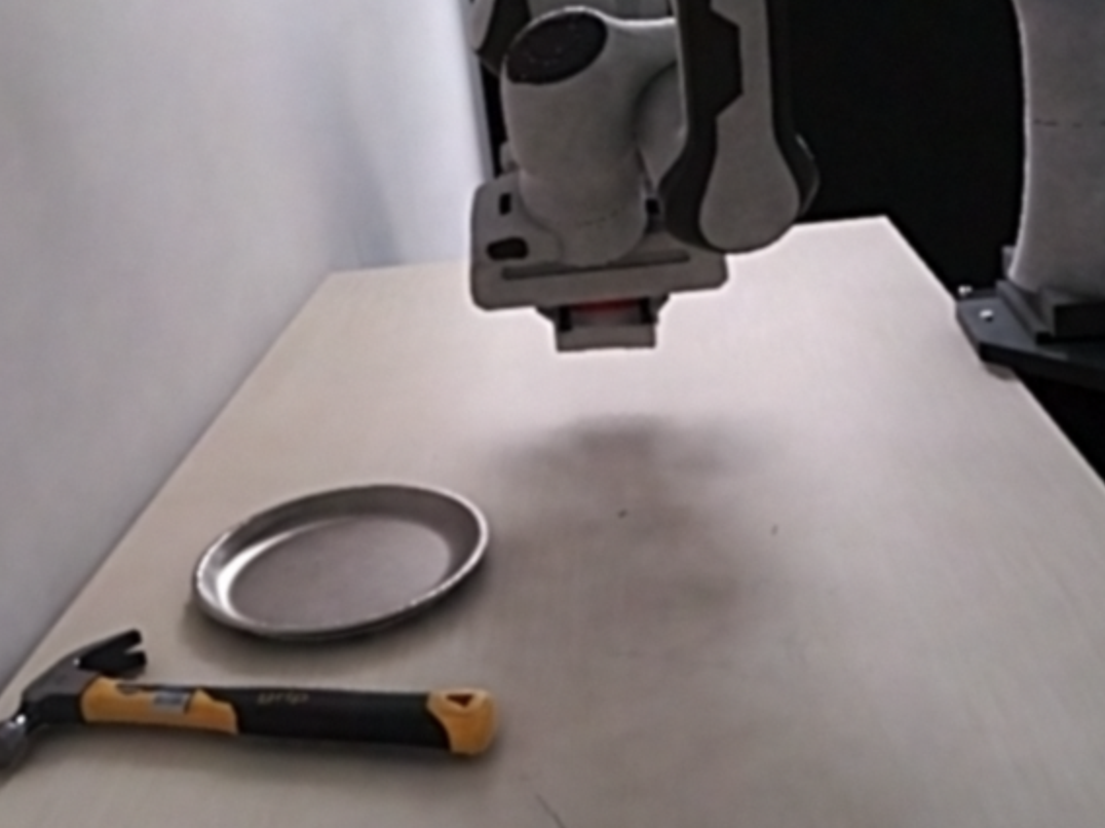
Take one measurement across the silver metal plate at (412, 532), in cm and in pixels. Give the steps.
Real size ≈ 19.9 cm
Edges: (193, 591), (487, 532)
Size in pixels = sqrt((487 - 193)^2 + (591 - 532)^2) = 300 px
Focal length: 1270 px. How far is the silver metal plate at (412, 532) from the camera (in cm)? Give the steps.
Depth = focal length * real size / size in pixels = 1270 * 19.9 / 300 = 84.2 cm
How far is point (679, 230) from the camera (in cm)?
80.7
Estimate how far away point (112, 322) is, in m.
0.990
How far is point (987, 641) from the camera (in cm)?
69.2
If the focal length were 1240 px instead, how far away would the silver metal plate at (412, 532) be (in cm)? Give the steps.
Depth = focal length * real size / size in pixels = 1240 * 19.9 / 300 = 82.3 cm
